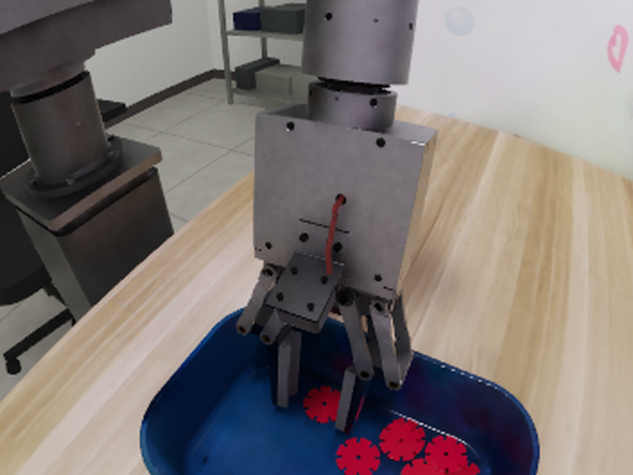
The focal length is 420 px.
[request] What's the camera depth reading for the spot at pixel 497,466? Use a full sentence.
[reply] The camera sees the spot at pixel 497,466 at a depth of 25.1 cm.
[request] Estimate the camera's range to the spot at pixel 241,361. Use a full sentence.
[reply] The estimated depth of the spot at pixel 241,361 from the camera is 32.3 cm.
[request] Which of the red notched disc at 424,468 and the spot at pixel 580,203 is at the front, depth-wise? Use a full sentence.
[reply] Comparing the red notched disc at 424,468 with the spot at pixel 580,203, the nearer to the camera is the red notched disc at 424,468.
[request] depth of the spot at pixel 189,440
Use a full sentence.
[reply] The distance between the lens and the spot at pixel 189,440 is 27.8 cm.
[request] What's the depth to the spot at pixel 113,199? Use a full sentence.
[reply] The spot at pixel 113,199 appears at a camera distance of 46.6 cm.
[request] What is the distance between the camera and the spot at pixel 86,144? Use a full sentence.
[reply] The camera sees the spot at pixel 86,144 at a depth of 42.8 cm.
